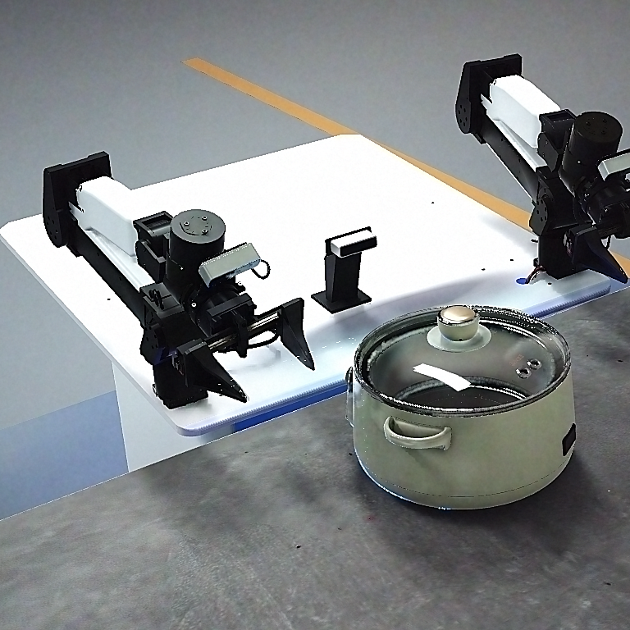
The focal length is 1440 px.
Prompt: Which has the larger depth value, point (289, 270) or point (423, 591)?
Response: I'd go with point (289, 270).

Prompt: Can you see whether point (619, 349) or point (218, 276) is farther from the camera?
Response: I think point (619, 349).

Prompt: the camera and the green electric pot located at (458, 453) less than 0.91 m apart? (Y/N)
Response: N.

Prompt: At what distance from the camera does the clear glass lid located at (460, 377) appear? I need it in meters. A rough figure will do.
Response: That's 1.5 m.

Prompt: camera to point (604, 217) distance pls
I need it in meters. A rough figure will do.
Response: That's 1.9 m.

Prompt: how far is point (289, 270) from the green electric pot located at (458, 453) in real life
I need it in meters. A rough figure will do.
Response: They're about 0.7 m apart.

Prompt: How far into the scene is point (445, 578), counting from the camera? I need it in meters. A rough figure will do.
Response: Looks like 1.5 m.

